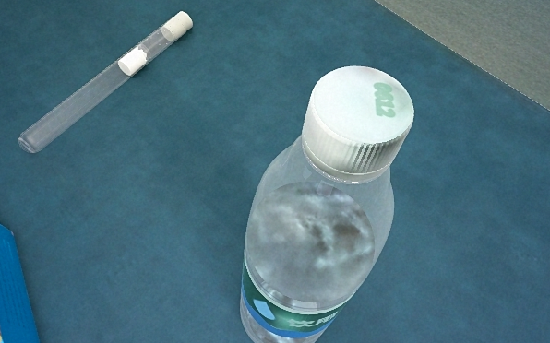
Comparing the clear tube @ <74, 111> with pixel <84, 269>, the nearer to the camera is pixel <84, 269>.
Comparing pixel <18, 312> with the clear water bottle @ <300, 242>, the nearer to the camera is the clear water bottle @ <300, 242>.
Comparing pixel <357, 74> with pixel <186, 187>, the nearer to the camera is pixel <357, 74>.
Comparing pixel <265, 14> with pixel <378, 156>, the nearer to the camera is pixel <378, 156>.
Pixel <376, 9> appears at a camera distance of 19.7 in.
The vector from the clear tube @ <74, 111> to the clear water bottle @ <300, 242> has a length of 11.8 in.
A string stretched from pixel <186, 187> to pixel <376, 9> would measure 12.6 in.
